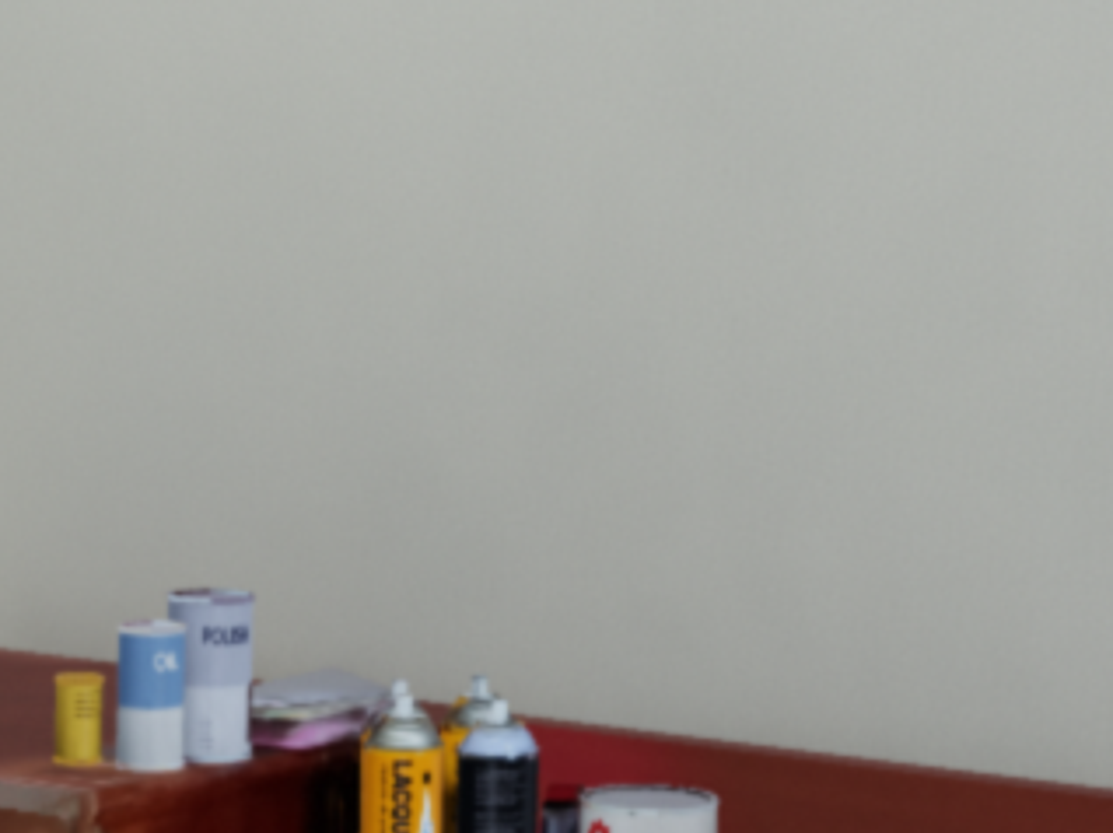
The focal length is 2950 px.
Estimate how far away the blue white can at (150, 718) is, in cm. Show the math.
Real span: about 9.2 cm
Opposite edges: (150, 655), (150, 769)
Span in pixels = 769 - 655 = 114 px
Distance from the camera = focal length * real span / span in pixels = 2950 * 9.2 / 114 = 238.1 cm
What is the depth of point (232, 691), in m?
2.417
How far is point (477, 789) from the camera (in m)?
2.417
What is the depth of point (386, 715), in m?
2.464
